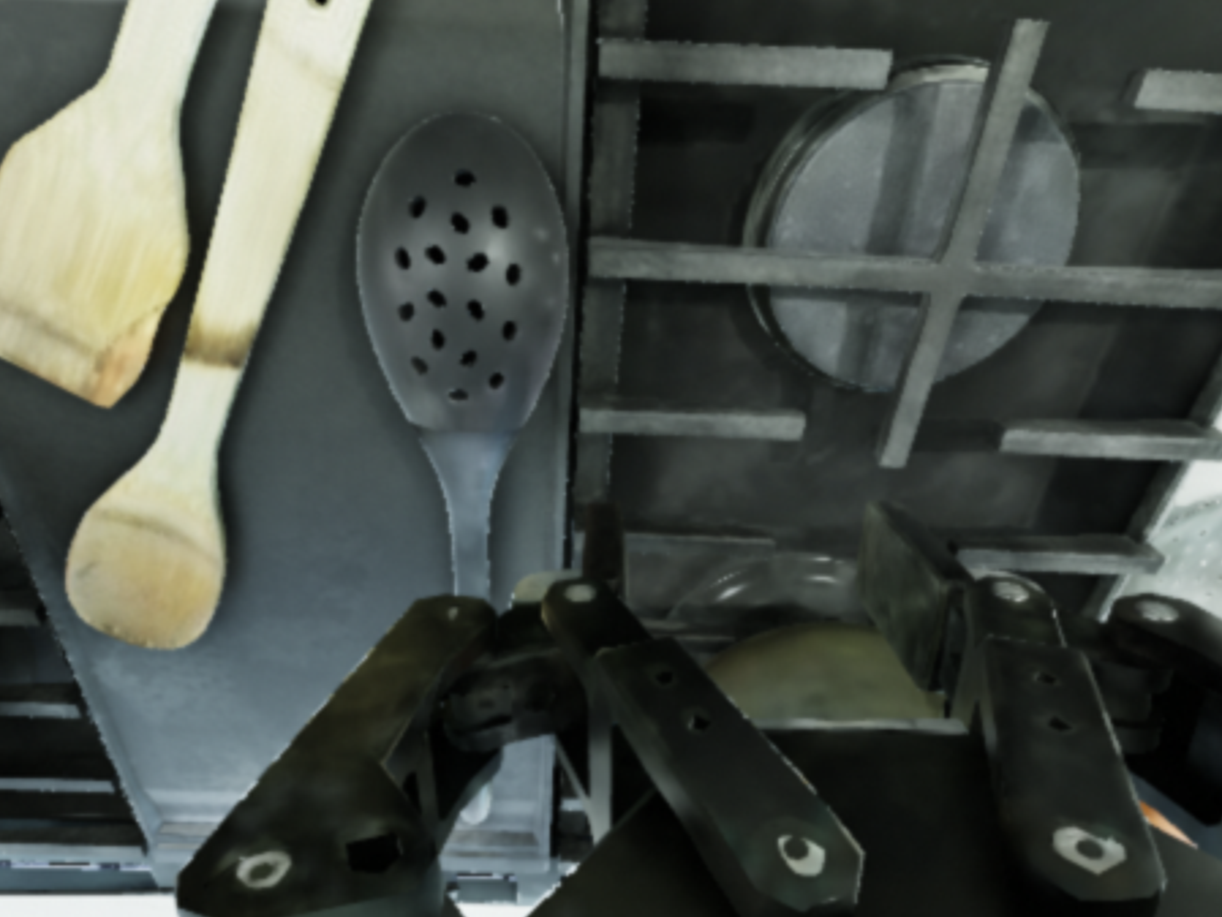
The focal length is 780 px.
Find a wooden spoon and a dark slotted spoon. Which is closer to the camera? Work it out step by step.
Wooden spoon: at (153, 580), depth ≈ 33.9 cm
Dark slotted spoon: at (442, 417), depth ≈ 26.4 cm
Depths: 26.4 < 33.9
Closer: dark slotted spoon
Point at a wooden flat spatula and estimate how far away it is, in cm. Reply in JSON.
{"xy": [96, 254], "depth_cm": 25.9}
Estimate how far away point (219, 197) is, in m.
0.258
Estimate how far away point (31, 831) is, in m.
0.458
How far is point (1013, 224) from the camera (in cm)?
28.5
